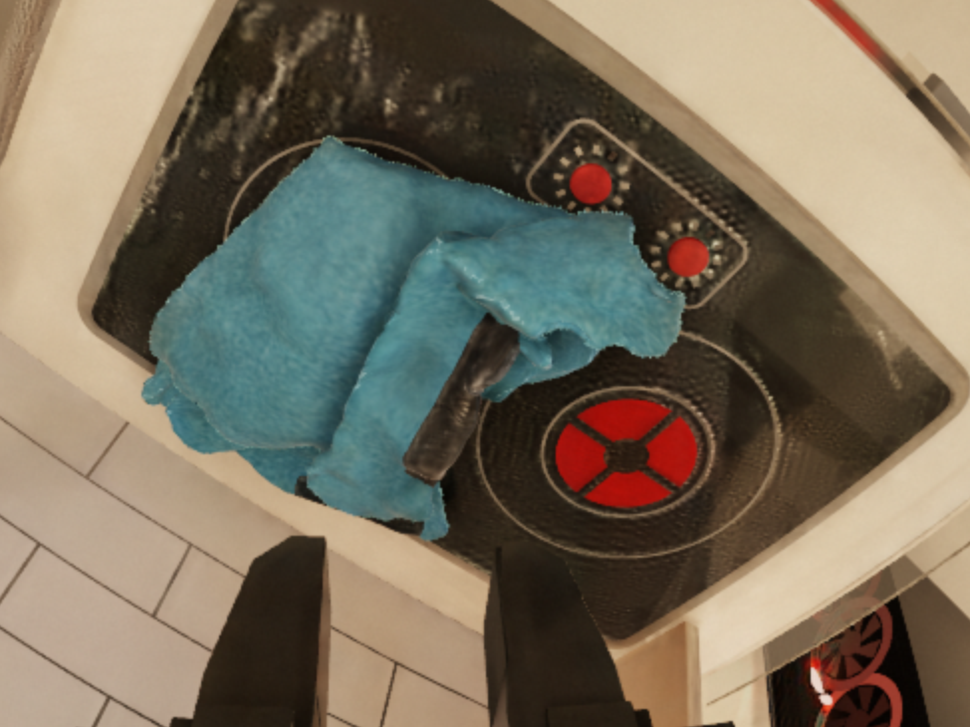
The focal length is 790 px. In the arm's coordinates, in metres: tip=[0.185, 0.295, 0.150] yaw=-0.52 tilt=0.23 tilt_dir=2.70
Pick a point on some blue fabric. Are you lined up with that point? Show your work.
Blue fabric: at (383, 283)
Where the gripper would land: (475, 309)
Gap right in the picture ≈ -0.026 m
Gap up in the picture ≈ 0.003 m
Picture right, in the arm's axes = (cos(yaw), sin(yaw)) = (cos(-0.52), sin(-0.52)) = (0.868, -0.497)
Picture up, in the arm's axes = (-sin(yaw), cos(yaw)) = (0.497, 0.868)
Move = gap right · picture right + gap up · picture up = -0.026 · (0.868, -0.497) + 0.003 · (0.497, 0.868) = (-0.021, 0.016) m
Target = tip + move = (0.185, 0.295) + (-0.021, 0.016) = (0.164, 0.311) m
Length of the move = √((-0.021)² + 0.016²) = 0.026 m
Lined up (within 0.02 m)? 0.026 ≥ 0.02, so no
